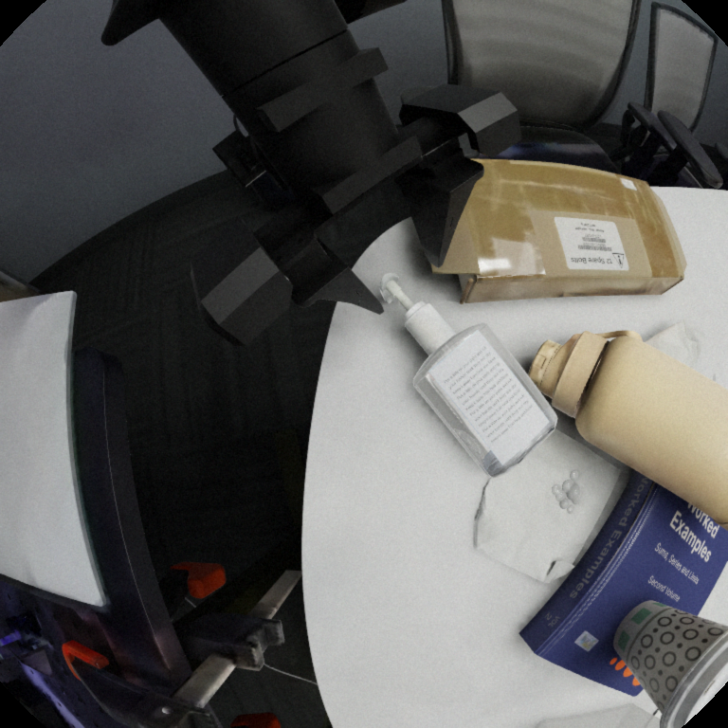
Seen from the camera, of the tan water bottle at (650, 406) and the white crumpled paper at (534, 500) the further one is the white crumpled paper.
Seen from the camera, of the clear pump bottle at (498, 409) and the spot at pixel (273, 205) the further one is the spot at pixel (273, 205).
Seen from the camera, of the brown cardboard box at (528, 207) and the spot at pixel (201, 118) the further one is the spot at pixel (201, 118).
